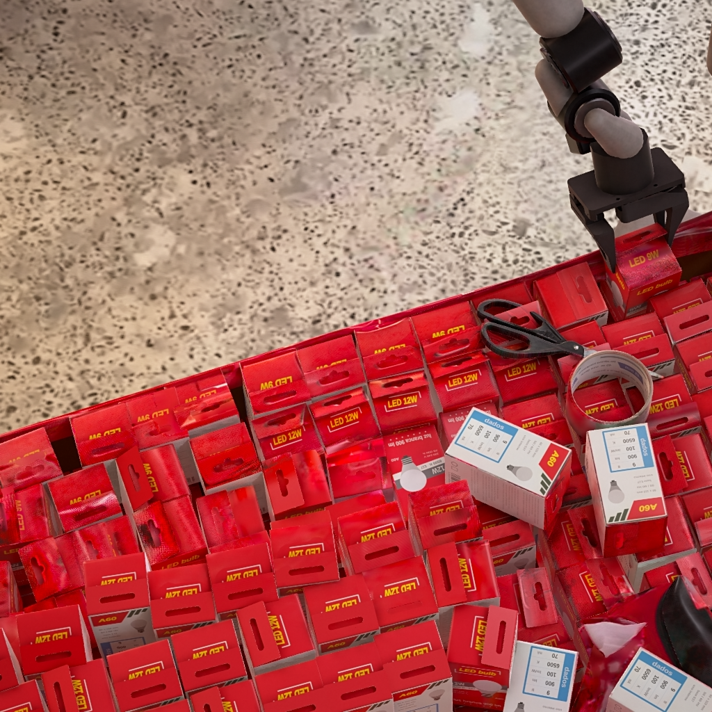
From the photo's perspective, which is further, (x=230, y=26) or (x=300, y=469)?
(x=230, y=26)

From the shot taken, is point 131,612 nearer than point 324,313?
Yes

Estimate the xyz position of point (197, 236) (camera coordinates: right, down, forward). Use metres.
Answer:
(-0.234, -0.178, 3.700)

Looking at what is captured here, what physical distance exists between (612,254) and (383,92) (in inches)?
54.53

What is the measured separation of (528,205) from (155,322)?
1.896 feet

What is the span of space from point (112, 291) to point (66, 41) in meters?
0.461

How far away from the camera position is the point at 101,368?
11.798ft

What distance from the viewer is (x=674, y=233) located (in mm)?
2490

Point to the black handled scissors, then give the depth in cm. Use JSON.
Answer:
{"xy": [556, 343], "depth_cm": 247.7}

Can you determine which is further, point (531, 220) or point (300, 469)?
point (531, 220)

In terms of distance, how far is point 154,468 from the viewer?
2.440 m

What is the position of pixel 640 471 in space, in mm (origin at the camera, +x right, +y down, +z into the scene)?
(269, 109, 2365)

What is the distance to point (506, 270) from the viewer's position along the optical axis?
3.650 meters

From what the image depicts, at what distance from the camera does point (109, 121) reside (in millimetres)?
3805

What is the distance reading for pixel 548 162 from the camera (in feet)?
12.265

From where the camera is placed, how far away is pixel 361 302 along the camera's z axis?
11.922ft

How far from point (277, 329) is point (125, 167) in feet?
1.212

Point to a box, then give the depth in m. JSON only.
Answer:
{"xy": [503, 462], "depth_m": 2.366}

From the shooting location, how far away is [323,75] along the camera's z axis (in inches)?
150.86
